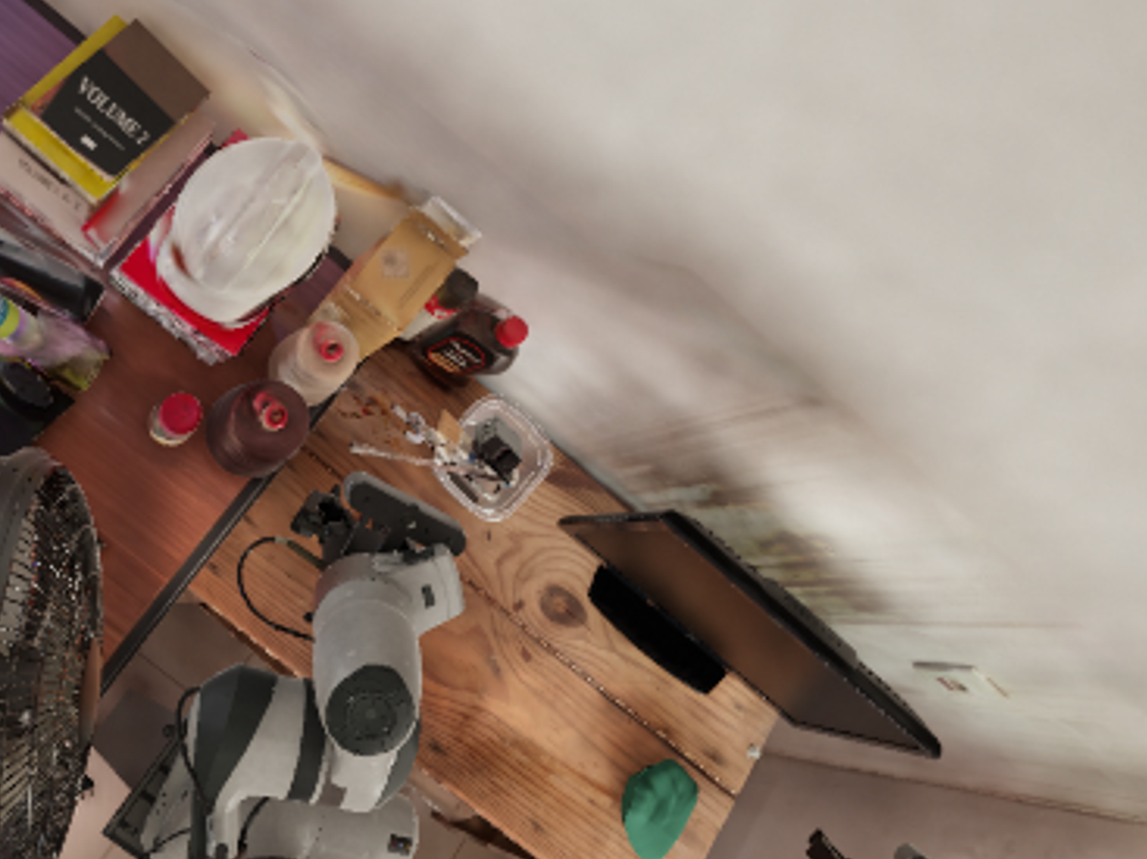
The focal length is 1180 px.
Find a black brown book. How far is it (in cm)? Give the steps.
Position in the image: (126, 67)
Edge pixels: (84, 62), (156, 144)
Size in the image = √((156 - 84)² + (144 - 62)²) = 109 px
Real size ≈ 15.1 cm
Distance = focal length × real size / size in the image = 1180 × 15.1 / 109 = 163.5 cm
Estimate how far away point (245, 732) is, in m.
0.931
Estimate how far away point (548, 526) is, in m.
2.006
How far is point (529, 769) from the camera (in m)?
1.911
